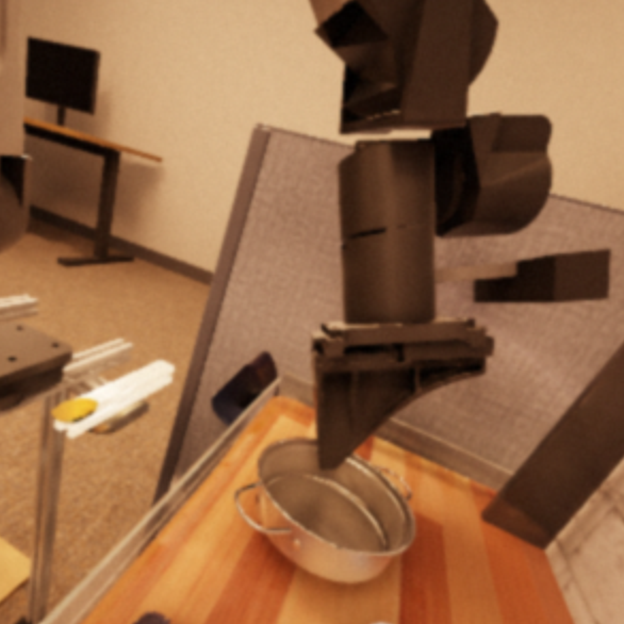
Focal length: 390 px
distance camera pixel (x=522, y=265)
Answer in cm. Answer in a sentence.
I'd say 26.3 centimeters.
Is it more than 64 centimeters from the camera to pixel (x=493, y=290)?
No.
Distance of pixel (x=458, y=565) from the lens? Answer in cm. Answer in a sentence.
I'd say 25.7 centimeters.
Can you tell if the silver metal pot at (x=369, y=512) is more than 10 centimeters away from the camera?
Yes.
Of pixel (x=79, y=478) and pixel (x=130, y=309), which is a longer way from the camera? Tell me briefly.
Pixel (x=130, y=309), by depth.
camera to pixel (x=429, y=239) distance pls
Answer in cm. Tell me briefly.
25.5 centimeters, roughly.
Camera distance of pixel (x=39, y=294)? Answer in cm. Tell me briefly.
Looks like 160.4 centimeters.
